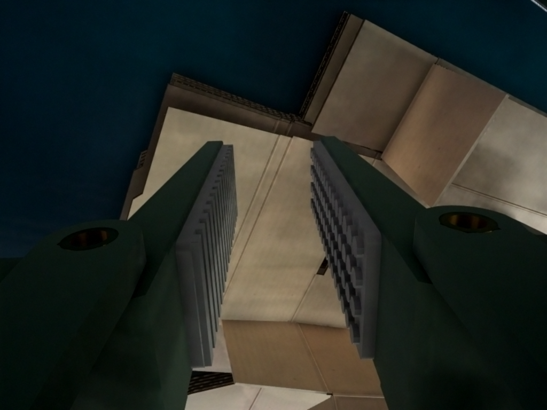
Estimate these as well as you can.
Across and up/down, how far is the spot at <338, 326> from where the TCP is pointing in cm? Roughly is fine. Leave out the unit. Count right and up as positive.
4, -13
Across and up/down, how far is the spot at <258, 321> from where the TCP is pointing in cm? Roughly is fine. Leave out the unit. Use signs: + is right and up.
-1, -11
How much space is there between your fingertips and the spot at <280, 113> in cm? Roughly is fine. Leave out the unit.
8
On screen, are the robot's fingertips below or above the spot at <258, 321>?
above
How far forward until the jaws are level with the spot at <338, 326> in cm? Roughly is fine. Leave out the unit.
10
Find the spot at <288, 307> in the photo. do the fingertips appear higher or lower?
higher
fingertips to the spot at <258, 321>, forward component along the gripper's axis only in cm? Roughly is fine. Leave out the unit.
8
